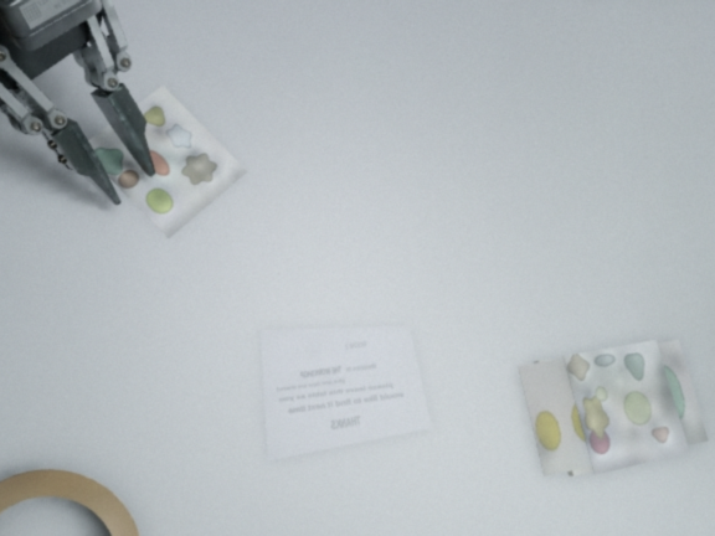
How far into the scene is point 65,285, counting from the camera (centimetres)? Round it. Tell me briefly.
Depth: 40 cm.

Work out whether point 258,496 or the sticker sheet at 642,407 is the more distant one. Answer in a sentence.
That's the sticker sheet at 642,407.

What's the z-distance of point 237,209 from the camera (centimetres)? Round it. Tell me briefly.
Maybe 44 cm.

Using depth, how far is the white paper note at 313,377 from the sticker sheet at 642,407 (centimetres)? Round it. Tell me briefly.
Close to 23 cm.

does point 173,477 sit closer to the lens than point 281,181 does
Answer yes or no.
yes

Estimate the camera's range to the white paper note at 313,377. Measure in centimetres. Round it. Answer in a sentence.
It's 43 cm away.

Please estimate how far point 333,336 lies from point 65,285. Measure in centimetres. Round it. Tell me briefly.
Best guess: 17 cm.

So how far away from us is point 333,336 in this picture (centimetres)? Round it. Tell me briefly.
About 44 cm.

